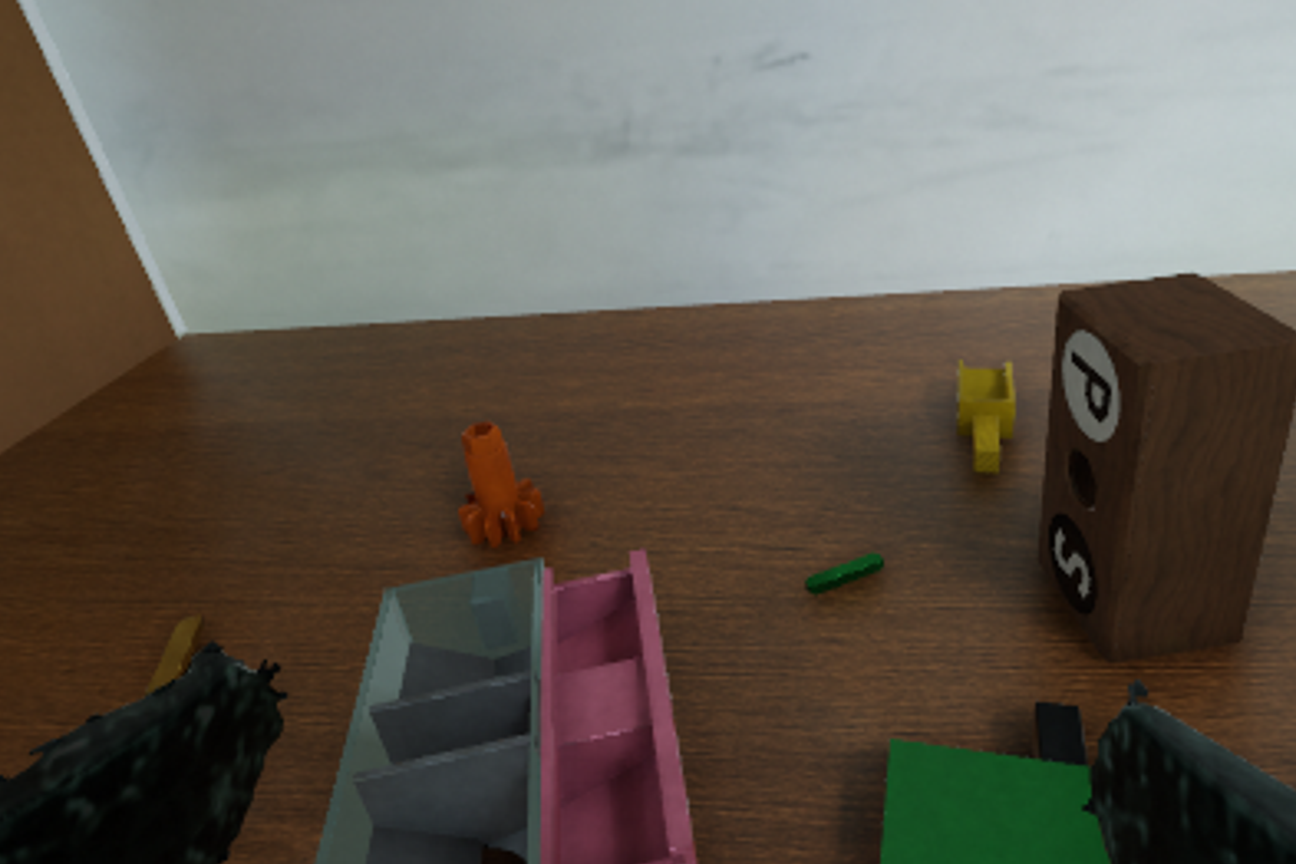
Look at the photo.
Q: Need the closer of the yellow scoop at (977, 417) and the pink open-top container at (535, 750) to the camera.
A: the pink open-top container
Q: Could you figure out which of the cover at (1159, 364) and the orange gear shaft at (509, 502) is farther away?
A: The orange gear shaft, it's more distant.
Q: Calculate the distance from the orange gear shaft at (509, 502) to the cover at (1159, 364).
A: My estimate is 0.287 meters.
